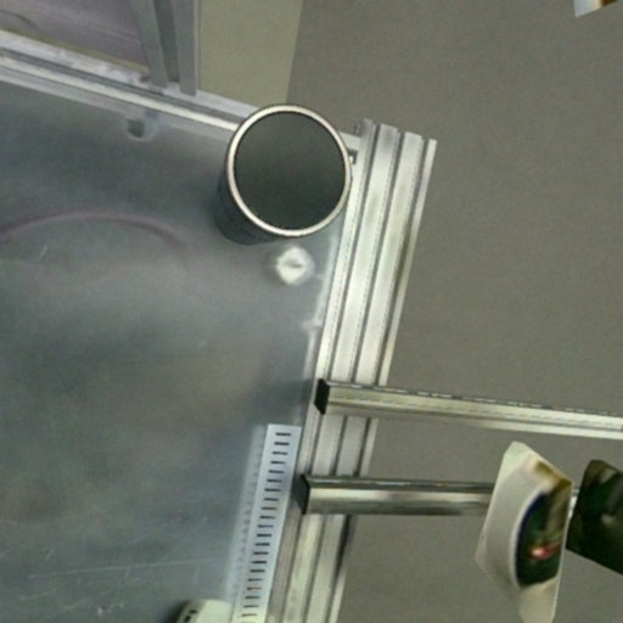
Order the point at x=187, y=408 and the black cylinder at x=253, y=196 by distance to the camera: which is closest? black cylinder at x=253, y=196
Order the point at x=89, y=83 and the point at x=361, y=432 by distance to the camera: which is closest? point at x=89, y=83
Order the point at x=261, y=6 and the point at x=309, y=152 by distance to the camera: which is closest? point at x=309, y=152
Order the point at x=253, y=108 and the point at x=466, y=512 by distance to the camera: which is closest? point at x=253, y=108
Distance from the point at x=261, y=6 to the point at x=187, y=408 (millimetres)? 1127
